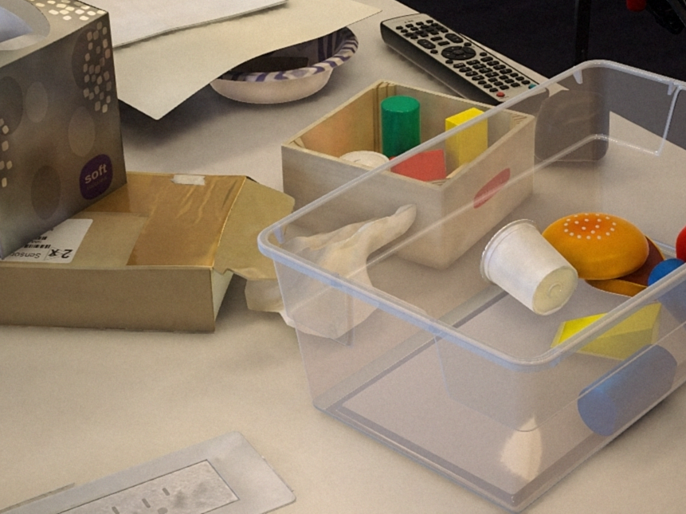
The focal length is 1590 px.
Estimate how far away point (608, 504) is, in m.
0.84
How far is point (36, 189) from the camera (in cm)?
99.6
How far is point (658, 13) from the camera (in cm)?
165.7
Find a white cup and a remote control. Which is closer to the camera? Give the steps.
White cup: pixel (527, 249), depth ≈ 99.6 cm
Remote control: pixel (506, 84), depth ≈ 128.3 cm
Depths: 99.6 < 128.3
Answer: white cup
